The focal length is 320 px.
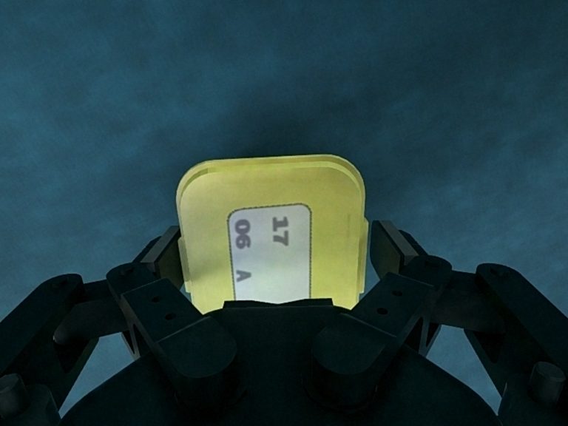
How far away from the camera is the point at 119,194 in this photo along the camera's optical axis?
0.189m

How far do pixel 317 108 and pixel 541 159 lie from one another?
136 mm

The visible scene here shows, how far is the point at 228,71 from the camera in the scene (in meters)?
0.167

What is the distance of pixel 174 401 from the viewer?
60 mm

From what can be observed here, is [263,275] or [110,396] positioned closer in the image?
[110,396]

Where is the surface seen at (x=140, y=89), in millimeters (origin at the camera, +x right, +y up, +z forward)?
(-77, 66, 169)

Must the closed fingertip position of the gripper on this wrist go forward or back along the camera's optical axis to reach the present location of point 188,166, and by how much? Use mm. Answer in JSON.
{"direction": "forward", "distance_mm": 28}

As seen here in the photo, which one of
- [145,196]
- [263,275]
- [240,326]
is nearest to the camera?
[240,326]

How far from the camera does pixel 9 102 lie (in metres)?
0.170

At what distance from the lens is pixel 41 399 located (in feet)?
0.226

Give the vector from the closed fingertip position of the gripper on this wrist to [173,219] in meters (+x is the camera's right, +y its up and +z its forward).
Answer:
(-0.067, 0.007, 0.039)

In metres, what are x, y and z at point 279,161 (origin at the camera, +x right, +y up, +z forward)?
(-0.002, 0.020, 0.121)

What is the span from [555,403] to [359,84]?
15.2 cm

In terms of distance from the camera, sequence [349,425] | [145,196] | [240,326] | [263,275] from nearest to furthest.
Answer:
[349,425] → [240,326] → [263,275] → [145,196]

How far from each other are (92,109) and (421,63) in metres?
0.178

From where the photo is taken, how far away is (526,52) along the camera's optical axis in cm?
16.6

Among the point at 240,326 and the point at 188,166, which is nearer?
the point at 240,326

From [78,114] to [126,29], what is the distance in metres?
0.053

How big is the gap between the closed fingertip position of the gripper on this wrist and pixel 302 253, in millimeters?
28

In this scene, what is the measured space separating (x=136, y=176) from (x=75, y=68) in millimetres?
62

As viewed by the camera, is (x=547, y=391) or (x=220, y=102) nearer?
(x=547, y=391)

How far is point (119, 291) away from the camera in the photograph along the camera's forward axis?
9.4cm

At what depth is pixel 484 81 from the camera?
17.1 cm

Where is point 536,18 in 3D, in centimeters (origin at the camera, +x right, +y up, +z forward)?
(12.9, 9.9, 16.1)

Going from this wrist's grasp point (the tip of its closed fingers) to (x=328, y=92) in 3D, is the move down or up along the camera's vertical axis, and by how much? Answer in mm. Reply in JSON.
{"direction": "up", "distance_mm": 77}

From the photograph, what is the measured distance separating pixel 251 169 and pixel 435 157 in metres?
0.121

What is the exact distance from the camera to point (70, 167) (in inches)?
7.19
